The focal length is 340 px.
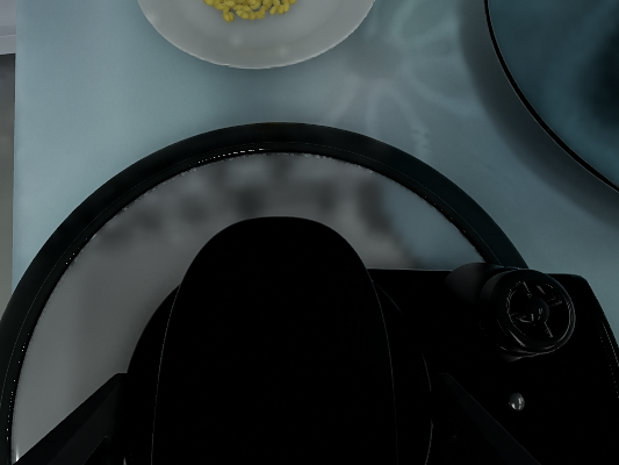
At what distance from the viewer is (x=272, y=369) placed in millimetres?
79

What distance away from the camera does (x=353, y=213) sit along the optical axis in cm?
14.3

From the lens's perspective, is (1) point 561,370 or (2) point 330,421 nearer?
(2) point 330,421

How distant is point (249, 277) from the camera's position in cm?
8.8

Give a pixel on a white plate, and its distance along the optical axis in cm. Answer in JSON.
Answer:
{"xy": [171, 20], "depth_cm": 19.7}

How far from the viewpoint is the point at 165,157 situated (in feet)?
0.496

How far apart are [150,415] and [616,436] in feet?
0.500

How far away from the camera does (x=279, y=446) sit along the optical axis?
0.075 metres

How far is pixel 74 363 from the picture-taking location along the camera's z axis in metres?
0.123

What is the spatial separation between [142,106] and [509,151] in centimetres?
21.6

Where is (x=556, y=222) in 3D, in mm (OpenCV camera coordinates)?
(135, -5, 192)

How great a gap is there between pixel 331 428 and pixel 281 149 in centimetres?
11.3

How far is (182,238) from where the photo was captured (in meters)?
0.136

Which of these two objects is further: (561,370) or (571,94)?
(571,94)

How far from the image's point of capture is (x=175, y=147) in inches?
6.05

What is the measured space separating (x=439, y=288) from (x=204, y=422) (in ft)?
0.298

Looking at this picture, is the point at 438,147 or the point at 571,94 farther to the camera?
the point at 438,147

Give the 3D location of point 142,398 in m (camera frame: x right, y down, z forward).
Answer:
(-0.054, 0.053, 0.107)
